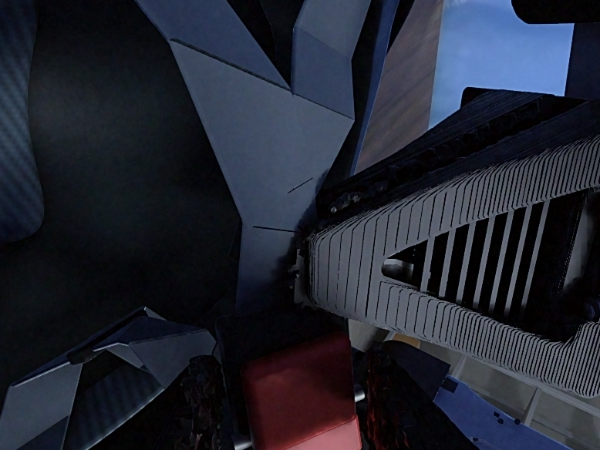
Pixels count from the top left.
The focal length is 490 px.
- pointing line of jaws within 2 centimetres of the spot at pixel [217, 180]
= no
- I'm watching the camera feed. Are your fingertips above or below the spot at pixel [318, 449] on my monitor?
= above
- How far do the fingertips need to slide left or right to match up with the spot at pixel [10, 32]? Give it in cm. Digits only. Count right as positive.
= -8.5
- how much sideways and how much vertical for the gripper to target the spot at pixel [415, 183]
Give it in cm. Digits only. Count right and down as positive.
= [2.5, -3.6]
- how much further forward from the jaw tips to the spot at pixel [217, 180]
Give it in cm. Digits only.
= 11.4
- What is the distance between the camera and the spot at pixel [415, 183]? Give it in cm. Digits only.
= 9.5
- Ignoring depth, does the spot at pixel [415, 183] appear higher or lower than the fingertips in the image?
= higher
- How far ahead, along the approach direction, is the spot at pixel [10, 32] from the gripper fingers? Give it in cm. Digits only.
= 9.7
